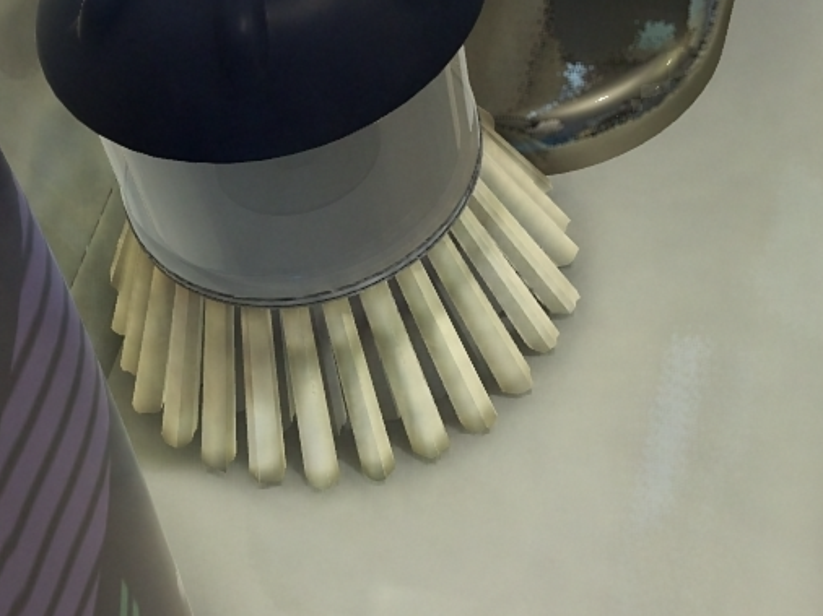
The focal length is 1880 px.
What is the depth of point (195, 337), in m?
0.275
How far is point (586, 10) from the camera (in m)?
0.301
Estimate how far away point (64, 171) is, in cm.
29.1
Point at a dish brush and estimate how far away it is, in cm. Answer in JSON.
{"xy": [381, 207], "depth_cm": 24.8}
